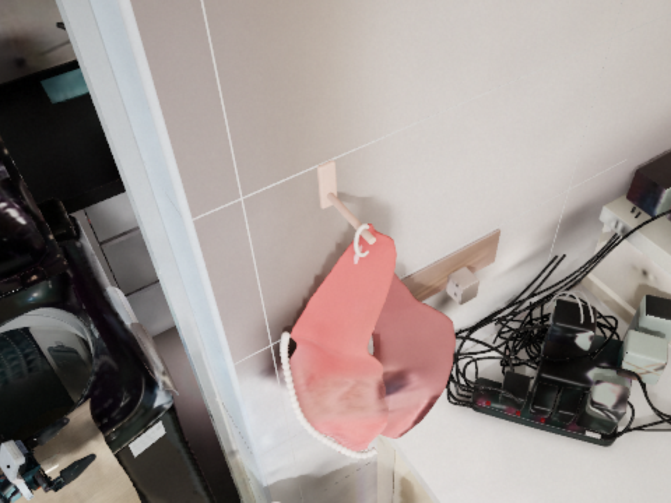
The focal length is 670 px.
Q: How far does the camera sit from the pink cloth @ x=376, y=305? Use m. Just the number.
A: 0.89
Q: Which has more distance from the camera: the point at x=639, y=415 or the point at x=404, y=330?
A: point at x=639, y=415
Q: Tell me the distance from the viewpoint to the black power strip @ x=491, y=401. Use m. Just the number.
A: 1.28
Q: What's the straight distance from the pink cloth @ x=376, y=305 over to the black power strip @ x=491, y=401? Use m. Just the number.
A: 0.51
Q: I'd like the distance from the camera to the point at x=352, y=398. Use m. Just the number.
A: 1.01
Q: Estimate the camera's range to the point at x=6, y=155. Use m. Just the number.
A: 1.31
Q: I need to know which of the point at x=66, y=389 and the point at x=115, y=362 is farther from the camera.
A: point at x=66, y=389
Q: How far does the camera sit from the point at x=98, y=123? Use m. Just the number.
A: 2.12
